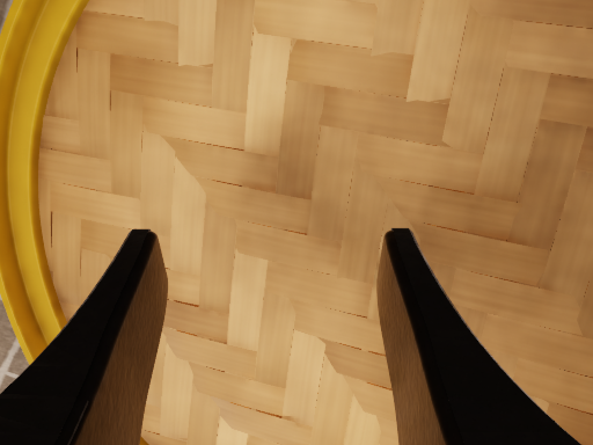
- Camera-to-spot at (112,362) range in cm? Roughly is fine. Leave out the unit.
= 11
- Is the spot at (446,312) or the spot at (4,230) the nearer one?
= spot at (446,312)
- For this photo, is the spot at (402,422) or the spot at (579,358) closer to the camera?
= spot at (402,422)
